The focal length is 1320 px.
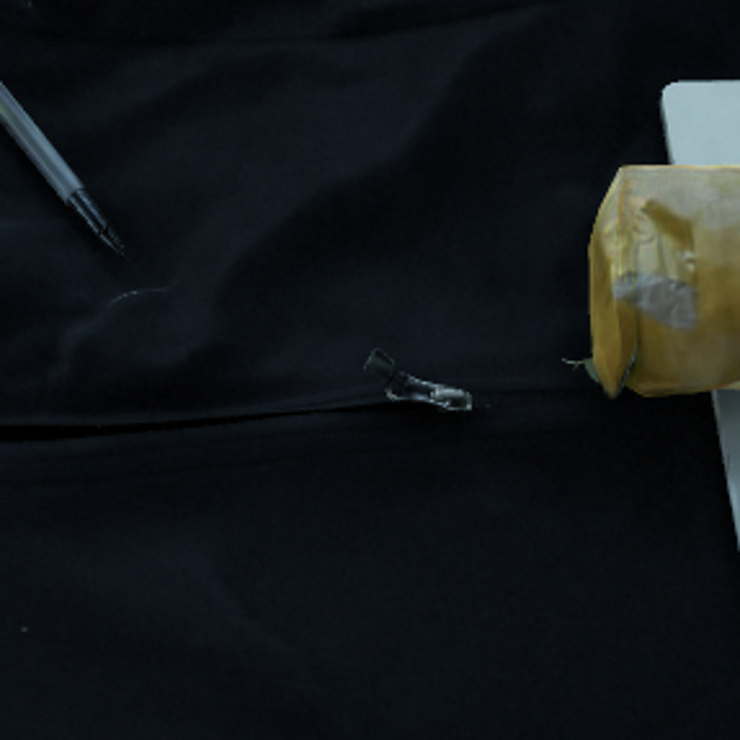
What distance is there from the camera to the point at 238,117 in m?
0.510

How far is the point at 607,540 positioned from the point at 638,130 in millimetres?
169

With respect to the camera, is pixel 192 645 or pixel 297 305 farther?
pixel 297 305

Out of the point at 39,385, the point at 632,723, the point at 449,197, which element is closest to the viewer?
the point at 632,723

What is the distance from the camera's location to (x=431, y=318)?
1.543ft

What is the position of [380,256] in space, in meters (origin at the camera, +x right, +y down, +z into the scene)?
(0.004, -0.041, 0.481)

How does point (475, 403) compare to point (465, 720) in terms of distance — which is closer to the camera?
point (465, 720)

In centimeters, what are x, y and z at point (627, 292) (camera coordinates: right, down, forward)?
(7.9, -2.4, 40.1)

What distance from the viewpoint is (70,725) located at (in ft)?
1.350

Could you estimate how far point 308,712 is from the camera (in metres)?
0.404

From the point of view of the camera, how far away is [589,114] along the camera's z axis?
50.4cm

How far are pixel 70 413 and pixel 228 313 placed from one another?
0.210 feet

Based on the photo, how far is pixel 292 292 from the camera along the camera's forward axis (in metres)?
0.473

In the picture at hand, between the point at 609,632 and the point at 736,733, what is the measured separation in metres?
0.047

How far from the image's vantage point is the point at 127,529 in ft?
1.436

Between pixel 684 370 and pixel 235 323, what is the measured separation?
6.16 inches

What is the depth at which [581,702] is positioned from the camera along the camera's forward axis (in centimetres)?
40.6
